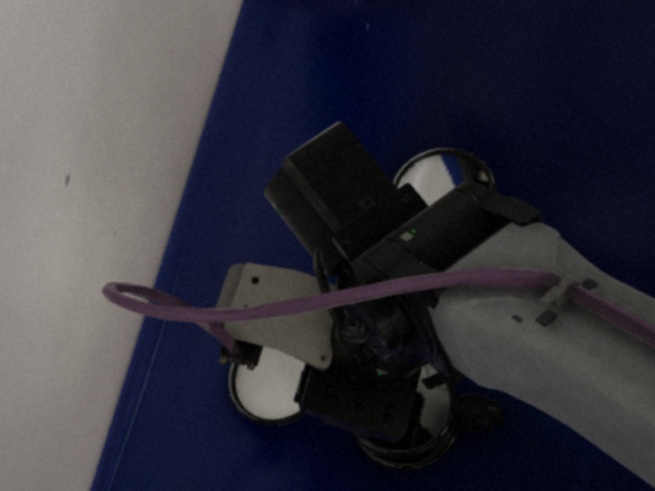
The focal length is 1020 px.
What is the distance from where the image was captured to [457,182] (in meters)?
0.771

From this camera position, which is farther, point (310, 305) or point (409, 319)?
point (409, 319)

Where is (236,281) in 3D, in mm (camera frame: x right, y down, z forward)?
(-57, 23, 635)

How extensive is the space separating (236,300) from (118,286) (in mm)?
148

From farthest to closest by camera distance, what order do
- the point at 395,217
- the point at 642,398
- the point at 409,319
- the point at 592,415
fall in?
the point at 395,217 → the point at 409,319 → the point at 592,415 → the point at 642,398

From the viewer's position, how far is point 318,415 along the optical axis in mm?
602

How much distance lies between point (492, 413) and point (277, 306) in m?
0.323

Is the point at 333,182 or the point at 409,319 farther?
the point at 333,182

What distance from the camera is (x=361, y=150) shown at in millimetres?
522

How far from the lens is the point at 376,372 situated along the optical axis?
1.889ft

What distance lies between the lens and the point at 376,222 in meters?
0.512

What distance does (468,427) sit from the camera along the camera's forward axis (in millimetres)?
730

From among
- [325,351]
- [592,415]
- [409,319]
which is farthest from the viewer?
[325,351]

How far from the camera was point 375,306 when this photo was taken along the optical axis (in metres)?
0.452

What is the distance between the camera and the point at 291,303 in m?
0.426

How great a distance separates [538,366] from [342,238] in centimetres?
15.0

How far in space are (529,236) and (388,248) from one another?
0.212 ft

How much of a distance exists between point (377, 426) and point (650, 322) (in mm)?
267

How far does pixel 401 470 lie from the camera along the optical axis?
2.342ft

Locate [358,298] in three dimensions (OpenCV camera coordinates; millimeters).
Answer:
(13, 22, 425)

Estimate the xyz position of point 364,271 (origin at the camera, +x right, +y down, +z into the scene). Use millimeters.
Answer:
(17, 12, 467)

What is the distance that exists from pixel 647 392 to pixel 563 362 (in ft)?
0.120

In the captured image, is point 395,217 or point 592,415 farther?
point 395,217
